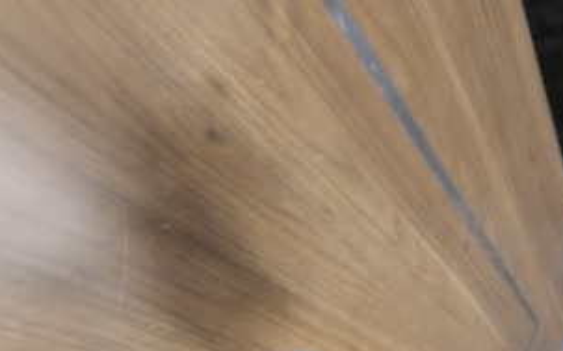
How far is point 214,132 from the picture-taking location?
25.1cm

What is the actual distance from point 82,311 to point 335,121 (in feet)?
0.799

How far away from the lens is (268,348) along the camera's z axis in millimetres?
289

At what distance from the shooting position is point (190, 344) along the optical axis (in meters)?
0.249

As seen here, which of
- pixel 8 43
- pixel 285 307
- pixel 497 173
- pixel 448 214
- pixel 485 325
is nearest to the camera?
pixel 8 43

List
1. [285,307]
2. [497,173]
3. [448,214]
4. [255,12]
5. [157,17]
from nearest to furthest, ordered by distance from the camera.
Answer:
[157,17] → [255,12] → [285,307] → [448,214] → [497,173]

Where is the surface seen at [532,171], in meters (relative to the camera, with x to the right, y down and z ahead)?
(0.424, -0.001, 0.557)

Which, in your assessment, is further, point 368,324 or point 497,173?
point 497,173

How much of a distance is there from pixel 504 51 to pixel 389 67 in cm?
23.1

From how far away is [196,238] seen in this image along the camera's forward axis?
0.811 ft

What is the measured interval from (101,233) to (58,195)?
0.104ft

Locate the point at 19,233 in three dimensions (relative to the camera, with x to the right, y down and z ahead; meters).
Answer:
(-0.146, 0.034, 0.192)

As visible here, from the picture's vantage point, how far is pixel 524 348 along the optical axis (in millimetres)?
643

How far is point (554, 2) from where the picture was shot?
534mm

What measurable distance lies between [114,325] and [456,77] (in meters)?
0.428

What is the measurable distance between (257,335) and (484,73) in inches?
16.50

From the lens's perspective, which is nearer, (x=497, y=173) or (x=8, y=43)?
(x=8, y=43)

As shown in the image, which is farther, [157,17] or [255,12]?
[255,12]

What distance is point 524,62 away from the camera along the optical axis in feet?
1.634

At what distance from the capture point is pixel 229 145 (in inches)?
10.15

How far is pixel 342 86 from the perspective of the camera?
0.314 metres

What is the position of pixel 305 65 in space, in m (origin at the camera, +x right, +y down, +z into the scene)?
(0.021, -0.086, 0.290)

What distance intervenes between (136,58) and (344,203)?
208mm
